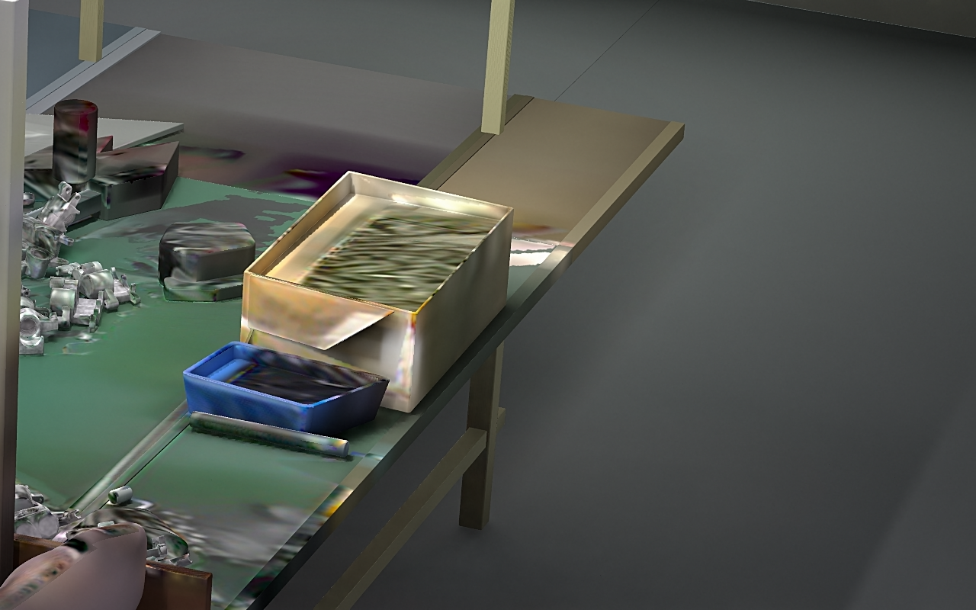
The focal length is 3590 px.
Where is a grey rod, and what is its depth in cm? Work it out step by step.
Pixel: (231, 427)
Edges: (190, 418), (349, 449)
Size in the image = sqrt((349 - 190)**2 + (449 - 418)**2) = 162 px
Real size ~ 20.1 cm
Distance from the camera = focal length * real size / size in the image = 3590 * 20.1 / 162 = 445.4 cm
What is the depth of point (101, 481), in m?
4.17
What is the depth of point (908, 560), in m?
5.79
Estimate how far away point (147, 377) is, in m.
4.47
